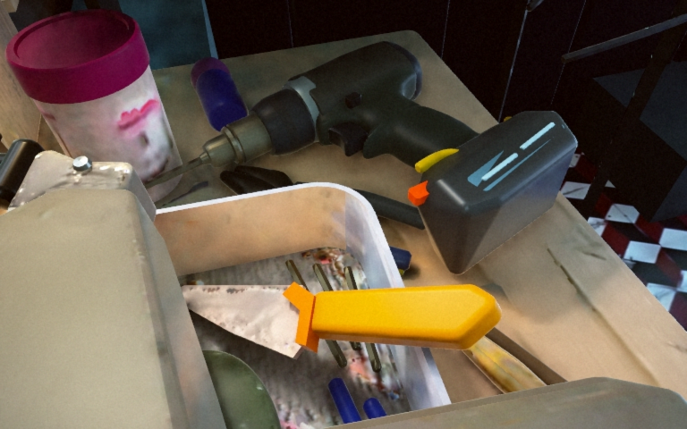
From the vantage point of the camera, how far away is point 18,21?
502mm

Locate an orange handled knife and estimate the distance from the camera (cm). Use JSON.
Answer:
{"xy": [408, 316], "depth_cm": 18.7}

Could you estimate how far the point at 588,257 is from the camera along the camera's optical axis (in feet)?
1.05

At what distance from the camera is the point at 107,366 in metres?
0.12

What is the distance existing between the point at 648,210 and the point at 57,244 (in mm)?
1210

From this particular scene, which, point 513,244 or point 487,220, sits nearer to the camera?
point 487,220

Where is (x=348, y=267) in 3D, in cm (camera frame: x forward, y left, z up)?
(26.9, -0.3, -2.9)

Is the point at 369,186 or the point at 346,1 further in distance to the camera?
the point at 346,1

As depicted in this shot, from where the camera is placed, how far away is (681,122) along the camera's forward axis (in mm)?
1056

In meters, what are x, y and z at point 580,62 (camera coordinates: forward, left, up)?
(1.135, -0.546, 0.350)

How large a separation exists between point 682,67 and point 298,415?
1.37 meters

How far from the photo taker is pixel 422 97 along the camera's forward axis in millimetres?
449

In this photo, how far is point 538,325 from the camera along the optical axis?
0.948ft

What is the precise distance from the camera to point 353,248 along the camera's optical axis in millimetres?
277

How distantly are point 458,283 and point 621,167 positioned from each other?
1030 mm

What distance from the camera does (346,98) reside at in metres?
0.37

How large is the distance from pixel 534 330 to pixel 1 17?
18.51 inches
